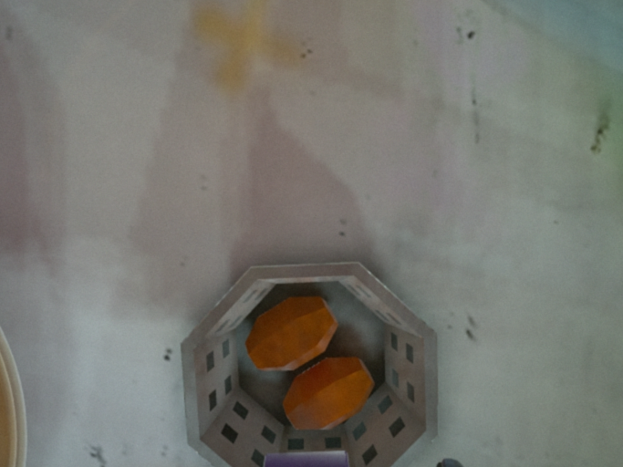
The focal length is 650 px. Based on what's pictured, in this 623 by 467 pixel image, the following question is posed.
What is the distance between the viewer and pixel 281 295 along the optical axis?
0.141 m

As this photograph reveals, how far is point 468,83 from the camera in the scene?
0.454 feet

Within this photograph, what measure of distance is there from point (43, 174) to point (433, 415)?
96mm

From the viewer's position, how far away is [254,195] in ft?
0.464

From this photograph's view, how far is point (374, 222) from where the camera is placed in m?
0.142

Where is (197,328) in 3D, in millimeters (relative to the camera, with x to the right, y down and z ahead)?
(-21, 18, 120)

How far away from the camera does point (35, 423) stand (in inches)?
5.84

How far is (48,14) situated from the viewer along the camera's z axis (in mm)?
137

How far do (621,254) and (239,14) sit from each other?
0.322ft

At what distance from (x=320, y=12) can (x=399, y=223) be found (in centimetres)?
4.8

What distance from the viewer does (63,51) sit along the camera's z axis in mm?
138

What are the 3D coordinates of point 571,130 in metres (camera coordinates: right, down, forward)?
(0.056, -0.022, 0.139)

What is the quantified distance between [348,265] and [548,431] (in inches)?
2.68

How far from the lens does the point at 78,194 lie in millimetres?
141

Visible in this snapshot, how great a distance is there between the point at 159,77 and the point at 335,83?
0.124 feet

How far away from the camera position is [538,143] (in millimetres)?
140

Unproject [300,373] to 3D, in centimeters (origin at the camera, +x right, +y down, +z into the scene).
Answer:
(-0.2, 3.1, 14.3)

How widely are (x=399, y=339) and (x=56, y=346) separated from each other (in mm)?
77
